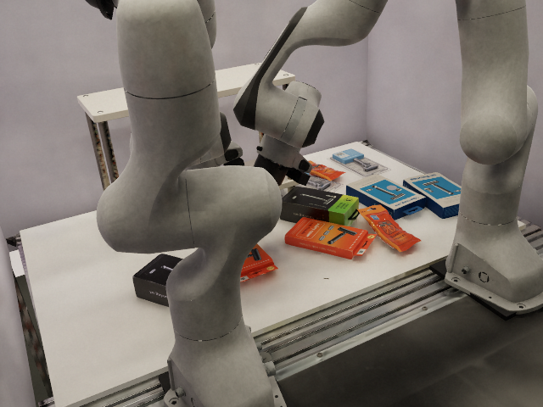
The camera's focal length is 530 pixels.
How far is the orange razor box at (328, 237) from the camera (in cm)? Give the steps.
Actual span: about 19.7 cm
Endpoints: (289, 230), (368, 246)
Span in the image = sqrt((368 - 289)^2 + (246 - 230)^2) = 81 px
Depth = focal length * actual span / span in the image = 530 * 19.7 / 81 = 128.9 cm
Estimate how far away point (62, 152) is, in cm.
142.9
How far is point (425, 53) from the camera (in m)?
1.544
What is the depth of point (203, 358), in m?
0.799
